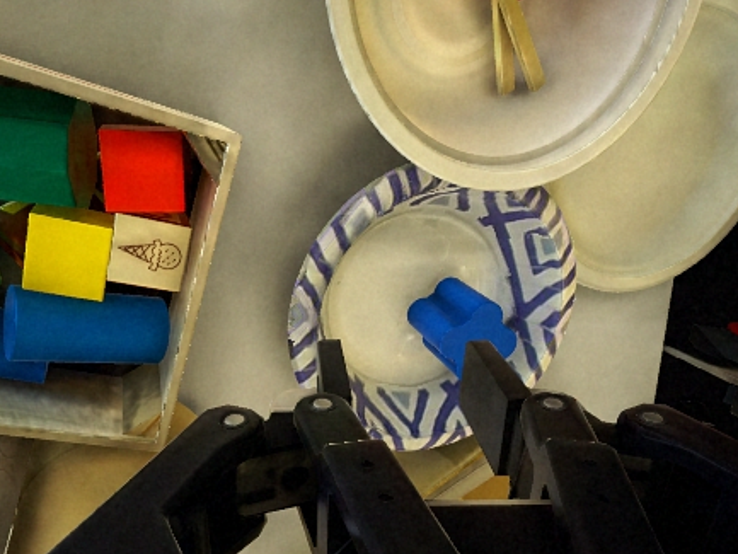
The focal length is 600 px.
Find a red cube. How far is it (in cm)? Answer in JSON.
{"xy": [140, 167], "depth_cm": 21.8}
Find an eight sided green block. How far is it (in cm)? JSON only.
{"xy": [43, 164], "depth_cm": 20.4}
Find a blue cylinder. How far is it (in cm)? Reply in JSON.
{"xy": [46, 340], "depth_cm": 22.4}
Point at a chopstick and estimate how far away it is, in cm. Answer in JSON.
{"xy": [536, 74], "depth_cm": 26.7}
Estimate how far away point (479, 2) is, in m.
0.27
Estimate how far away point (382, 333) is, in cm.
32.4
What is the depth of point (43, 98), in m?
0.21
